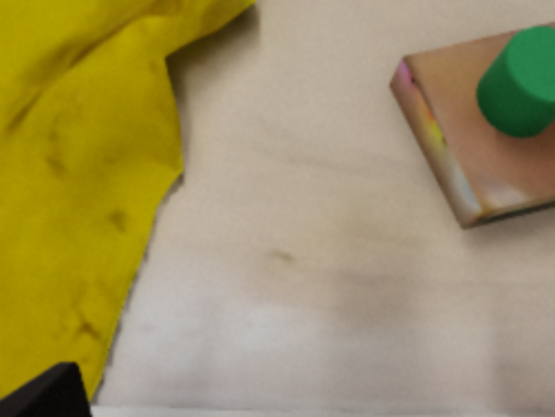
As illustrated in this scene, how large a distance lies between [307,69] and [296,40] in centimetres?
1.3

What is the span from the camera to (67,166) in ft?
0.704

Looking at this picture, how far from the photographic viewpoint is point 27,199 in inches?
8.49

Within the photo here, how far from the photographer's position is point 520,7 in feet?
0.865

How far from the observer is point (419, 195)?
23.2 cm

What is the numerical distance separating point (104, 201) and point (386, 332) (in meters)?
0.100

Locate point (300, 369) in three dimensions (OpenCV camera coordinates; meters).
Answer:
(0.008, 0.050, 0.209)

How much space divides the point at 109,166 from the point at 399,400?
4.67 inches

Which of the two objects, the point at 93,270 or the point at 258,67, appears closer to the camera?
the point at 93,270

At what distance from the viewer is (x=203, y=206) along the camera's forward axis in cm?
22.5

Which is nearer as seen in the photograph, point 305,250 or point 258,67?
point 305,250

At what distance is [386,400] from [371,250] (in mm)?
49

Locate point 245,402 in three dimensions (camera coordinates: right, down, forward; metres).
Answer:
(-0.009, 0.059, 0.204)

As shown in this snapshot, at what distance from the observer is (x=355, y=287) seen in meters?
0.219

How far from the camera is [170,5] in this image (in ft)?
0.723

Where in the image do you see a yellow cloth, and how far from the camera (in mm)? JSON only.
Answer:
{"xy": [84, 104], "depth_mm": 213}

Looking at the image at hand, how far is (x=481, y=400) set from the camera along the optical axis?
209mm

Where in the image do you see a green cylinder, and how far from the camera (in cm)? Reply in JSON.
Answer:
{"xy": [538, 91], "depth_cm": 20.0}
